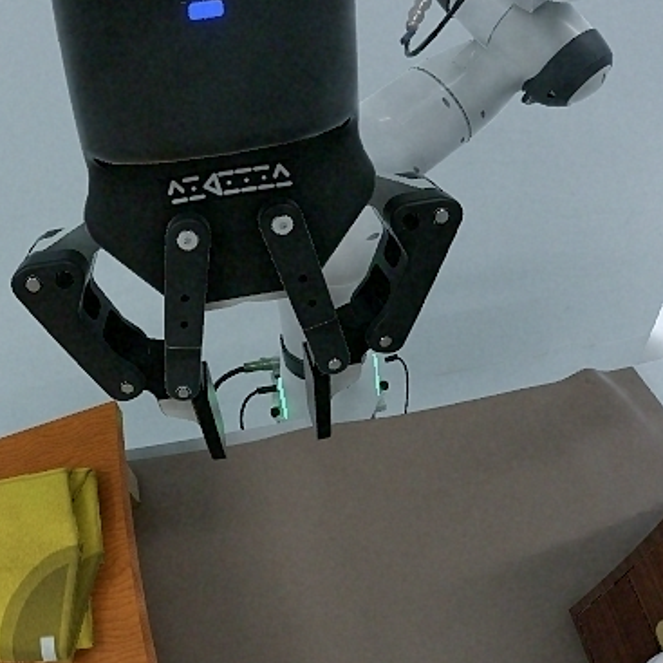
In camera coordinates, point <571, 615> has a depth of 328 mm.
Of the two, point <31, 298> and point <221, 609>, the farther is point <221, 609>.
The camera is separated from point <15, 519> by 299 mm.
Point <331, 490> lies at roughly 459 mm from the camera.
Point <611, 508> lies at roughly 409 mm from the camera.
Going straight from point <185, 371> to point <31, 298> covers 55 mm.
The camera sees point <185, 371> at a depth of 145 mm.
